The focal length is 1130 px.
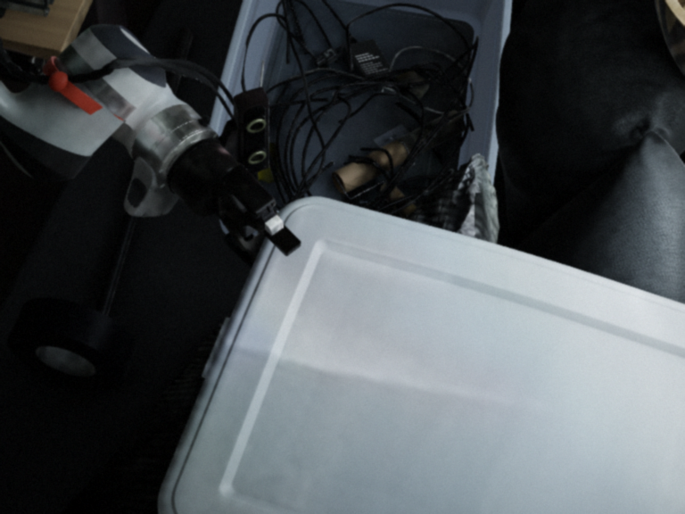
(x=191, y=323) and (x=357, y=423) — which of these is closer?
(x=357, y=423)

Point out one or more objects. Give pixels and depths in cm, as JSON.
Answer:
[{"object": "cardboard tube", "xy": [359, 173], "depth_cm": 167.6}, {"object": "black cables", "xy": [369, 63], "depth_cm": 178.8}, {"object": "dark grey roll", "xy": [75, 327], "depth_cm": 139.0}, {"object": "black rod", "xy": [119, 249], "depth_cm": 159.3}]

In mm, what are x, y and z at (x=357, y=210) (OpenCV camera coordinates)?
(16, -52, 1250)

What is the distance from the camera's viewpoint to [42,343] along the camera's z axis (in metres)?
1.416

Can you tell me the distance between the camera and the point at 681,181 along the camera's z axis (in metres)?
1.292

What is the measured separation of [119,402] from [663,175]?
752 millimetres

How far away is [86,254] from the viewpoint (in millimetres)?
1617

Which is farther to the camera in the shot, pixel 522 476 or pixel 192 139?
pixel 192 139

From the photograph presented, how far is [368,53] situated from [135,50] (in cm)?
68.1

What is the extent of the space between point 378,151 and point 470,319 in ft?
1.813

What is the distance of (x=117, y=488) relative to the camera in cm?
136.0

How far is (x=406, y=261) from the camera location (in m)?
1.221

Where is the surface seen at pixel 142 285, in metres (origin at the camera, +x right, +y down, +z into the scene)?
(-0.282, 0.040, 1.599)

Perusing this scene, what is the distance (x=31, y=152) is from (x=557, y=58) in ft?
2.286

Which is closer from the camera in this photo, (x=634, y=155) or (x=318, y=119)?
(x=634, y=155)

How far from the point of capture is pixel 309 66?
1.817 meters

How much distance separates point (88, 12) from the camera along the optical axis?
5.643 ft

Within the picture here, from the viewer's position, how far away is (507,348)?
118.6 centimetres
